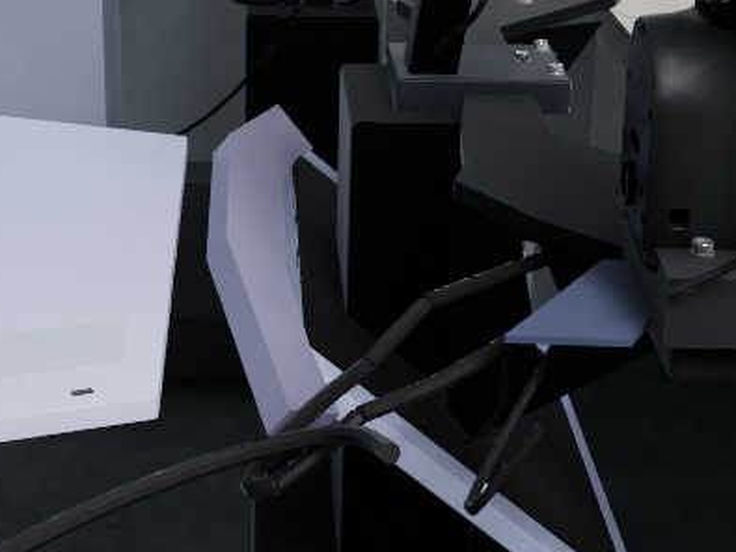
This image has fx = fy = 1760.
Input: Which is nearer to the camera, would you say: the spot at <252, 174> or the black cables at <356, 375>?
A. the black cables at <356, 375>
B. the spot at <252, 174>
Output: A
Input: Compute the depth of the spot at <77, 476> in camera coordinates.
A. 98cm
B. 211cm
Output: B
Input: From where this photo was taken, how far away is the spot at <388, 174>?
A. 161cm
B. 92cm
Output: B
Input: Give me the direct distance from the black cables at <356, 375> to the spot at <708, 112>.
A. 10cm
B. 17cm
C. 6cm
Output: B
